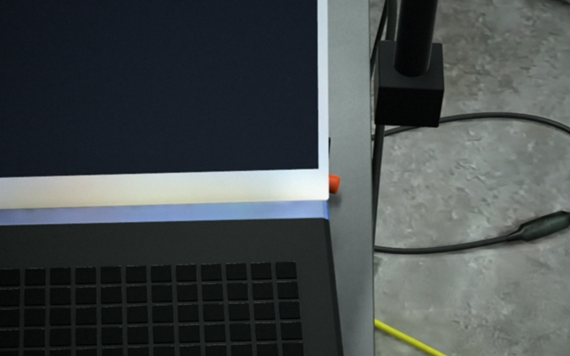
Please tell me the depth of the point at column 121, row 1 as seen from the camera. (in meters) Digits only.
1.57

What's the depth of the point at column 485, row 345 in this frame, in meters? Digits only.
2.66

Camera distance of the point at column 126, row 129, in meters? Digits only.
1.59

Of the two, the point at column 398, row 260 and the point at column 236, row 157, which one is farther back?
point at column 398, row 260

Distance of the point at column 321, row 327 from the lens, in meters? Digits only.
1.53

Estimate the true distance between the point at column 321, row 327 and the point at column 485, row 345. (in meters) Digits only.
1.15

